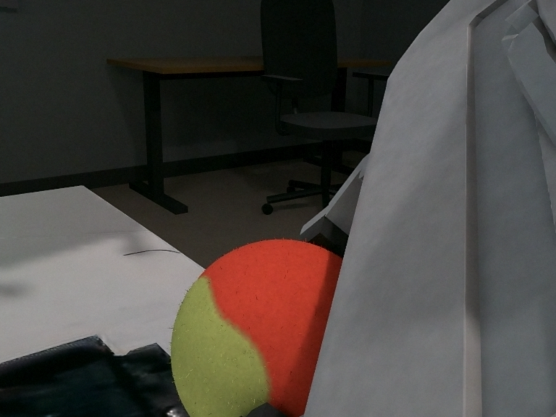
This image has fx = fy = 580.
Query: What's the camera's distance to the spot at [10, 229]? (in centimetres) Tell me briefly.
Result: Close to 51.0 cm.
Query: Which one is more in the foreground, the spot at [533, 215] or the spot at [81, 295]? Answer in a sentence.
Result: The spot at [533, 215] is in front.
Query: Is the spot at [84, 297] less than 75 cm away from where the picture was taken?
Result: Yes.
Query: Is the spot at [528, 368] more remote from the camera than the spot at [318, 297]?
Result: No.
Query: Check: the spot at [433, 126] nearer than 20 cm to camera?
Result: Yes.
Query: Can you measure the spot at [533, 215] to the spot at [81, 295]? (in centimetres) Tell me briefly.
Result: roughly 35.2 cm
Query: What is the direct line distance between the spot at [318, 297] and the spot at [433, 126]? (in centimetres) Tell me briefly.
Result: 5.3 cm
